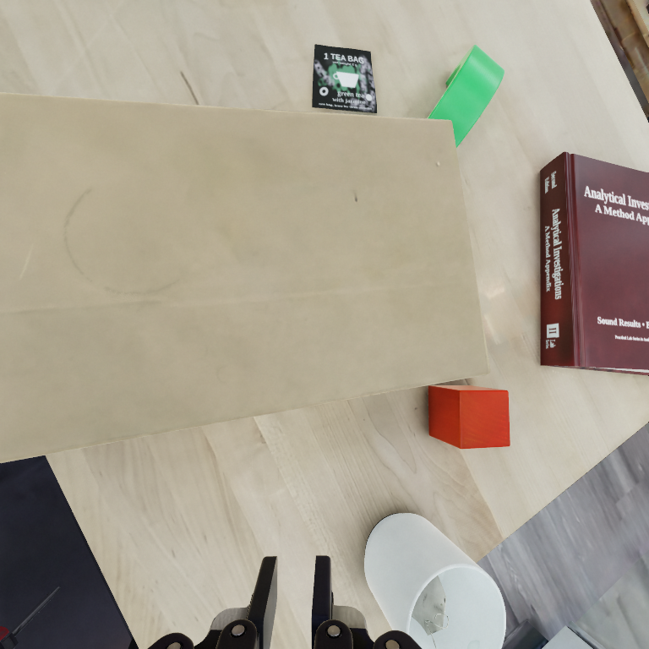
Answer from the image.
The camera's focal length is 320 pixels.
Forward distance along the approach axis, fingertips to the green arch block at (471,73), in mm? Answer in JSON. -> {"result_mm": 119}
Which one is closer to the fingertips here, the dark tea packet at (350,79) or the brown cardboard box at (198,223)? Answer in JSON. -> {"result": "brown cardboard box"}
In a straight line, how far is the spot at (199,439) from the fingertips, in mm? Answer in JSON. -> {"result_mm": 160}
How far to go forward till I'm level with the red block at (474,417), in mm? Answer in JSON. -> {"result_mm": 129}
